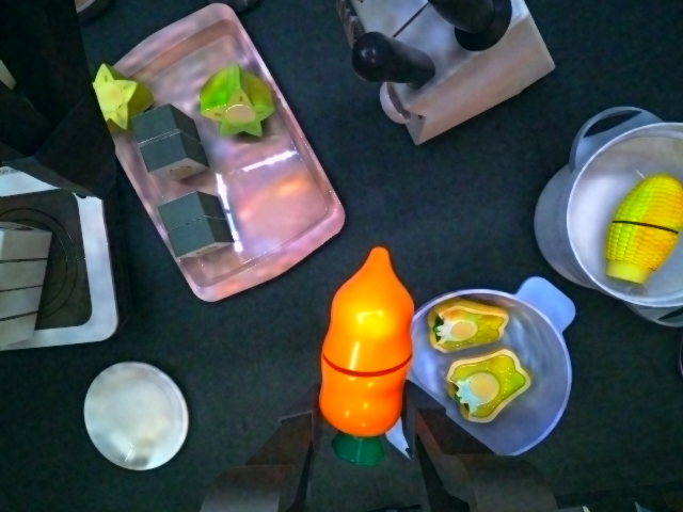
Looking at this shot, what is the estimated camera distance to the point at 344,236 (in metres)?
0.285

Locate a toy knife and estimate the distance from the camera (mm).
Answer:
(368, 61), 123 mm

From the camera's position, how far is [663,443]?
10.61 inches

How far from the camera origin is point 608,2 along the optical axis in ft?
0.848

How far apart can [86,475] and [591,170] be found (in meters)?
0.525

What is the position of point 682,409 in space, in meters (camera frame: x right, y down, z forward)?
(0.274, 0.123, 0.267)

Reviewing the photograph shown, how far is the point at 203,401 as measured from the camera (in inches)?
11.96

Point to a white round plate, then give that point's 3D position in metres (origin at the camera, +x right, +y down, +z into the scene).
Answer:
(144, 405), at (-0.182, 0.138, 0.306)

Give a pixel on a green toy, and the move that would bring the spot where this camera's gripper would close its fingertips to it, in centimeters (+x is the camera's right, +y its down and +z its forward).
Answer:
[239, 105], offset (-8.5, -17.5, 8.6)

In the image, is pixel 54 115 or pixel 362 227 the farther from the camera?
pixel 362 227

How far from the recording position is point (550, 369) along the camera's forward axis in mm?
238

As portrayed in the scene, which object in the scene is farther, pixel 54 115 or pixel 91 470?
pixel 91 470

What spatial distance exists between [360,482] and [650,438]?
0.242 metres

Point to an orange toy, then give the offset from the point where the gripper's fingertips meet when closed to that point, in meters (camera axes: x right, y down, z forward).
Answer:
(346,390), offset (-0.008, -0.014, -0.033)

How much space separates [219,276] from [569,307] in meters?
0.269

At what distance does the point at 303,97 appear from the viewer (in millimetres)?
283

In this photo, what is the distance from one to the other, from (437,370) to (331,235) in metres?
0.145

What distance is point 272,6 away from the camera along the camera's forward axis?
282 millimetres

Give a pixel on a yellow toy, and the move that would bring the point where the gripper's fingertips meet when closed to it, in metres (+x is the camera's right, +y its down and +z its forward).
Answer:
(662, 204), offset (0.208, -0.100, 0.068)

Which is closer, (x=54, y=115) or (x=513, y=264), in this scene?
(x=54, y=115)

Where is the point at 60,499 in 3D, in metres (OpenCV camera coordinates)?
(-0.273, 0.237, 0.322)

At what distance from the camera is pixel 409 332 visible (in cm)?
13.2
